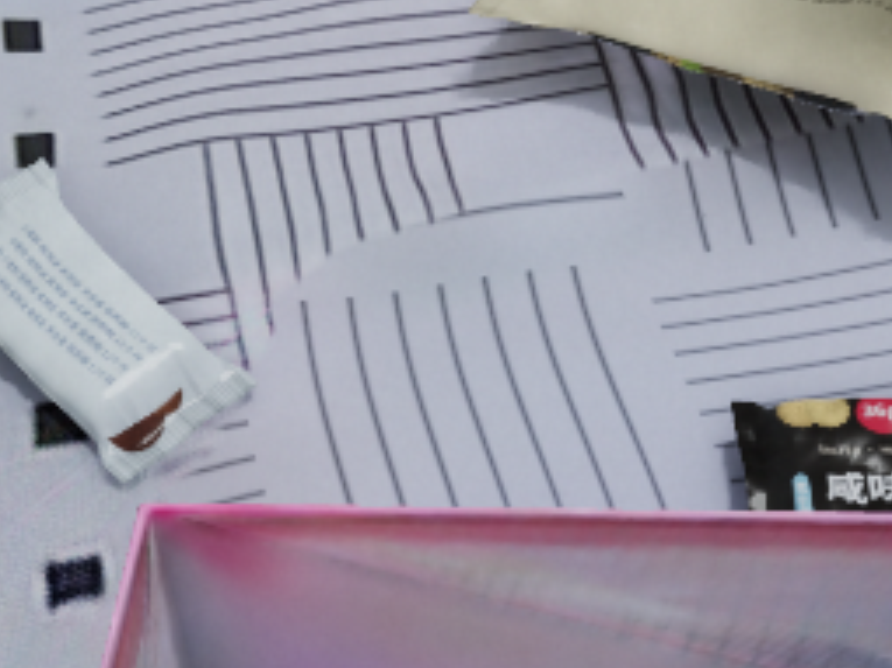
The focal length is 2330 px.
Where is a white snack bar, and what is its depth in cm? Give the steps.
Position in the image: (82, 337)
Edge pixels: (28, 374), (128, 279)
Size in pixels = sqrt((128 - 28)**2 + (374 - 279)**2) = 138 px
True size ~ 3.9 cm
Depth = focal length * true size / size in pixels = 2330 * 3.9 / 138 = 65.8 cm
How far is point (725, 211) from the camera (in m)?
0.690
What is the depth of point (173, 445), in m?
0.619
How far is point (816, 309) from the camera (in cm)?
66.1
